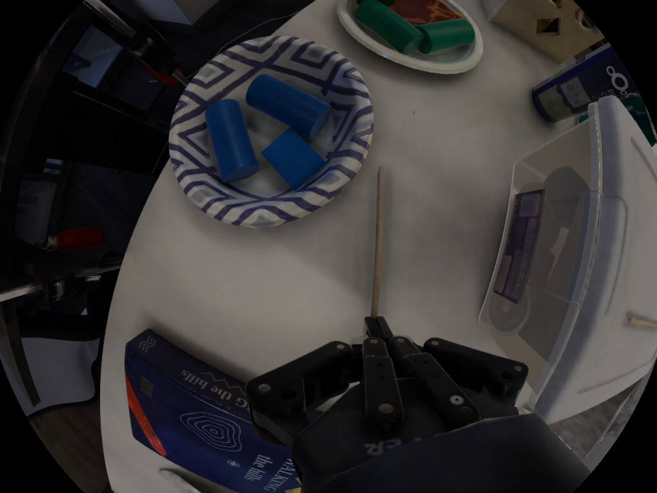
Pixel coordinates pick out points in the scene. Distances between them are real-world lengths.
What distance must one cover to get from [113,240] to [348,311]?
1429 millimetres

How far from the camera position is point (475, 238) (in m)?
0.18

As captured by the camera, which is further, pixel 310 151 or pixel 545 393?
pixel 310 151

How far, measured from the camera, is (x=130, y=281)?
0.19m

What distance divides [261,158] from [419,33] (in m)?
0.17

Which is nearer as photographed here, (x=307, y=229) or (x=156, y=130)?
(x=307, y=229)

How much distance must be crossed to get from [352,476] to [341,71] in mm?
196

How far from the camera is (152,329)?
19.6cm

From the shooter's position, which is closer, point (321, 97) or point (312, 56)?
point (312, 56)

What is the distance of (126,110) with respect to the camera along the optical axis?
2.210 ft

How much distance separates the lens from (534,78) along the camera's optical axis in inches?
6.28

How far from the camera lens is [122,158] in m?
0.21

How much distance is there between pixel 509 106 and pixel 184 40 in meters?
1.57

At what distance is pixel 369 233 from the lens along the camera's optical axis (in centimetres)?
18.3

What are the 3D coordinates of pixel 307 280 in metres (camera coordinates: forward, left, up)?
(0.188, 0.016, -0.027)

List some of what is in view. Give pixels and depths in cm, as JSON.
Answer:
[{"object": "wooden chopstick", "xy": [377, 270], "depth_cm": 15.5}, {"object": "green cylinder", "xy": [452, 31], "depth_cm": 13.1}, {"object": "blue cylinder", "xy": [308, 113], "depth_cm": 14.3}, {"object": "purple spray bottle", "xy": [552, 107], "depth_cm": 14.0}]

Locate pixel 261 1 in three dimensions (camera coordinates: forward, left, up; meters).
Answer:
(0.791, 0.374, 1.366)

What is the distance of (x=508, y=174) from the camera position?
0.575 ft
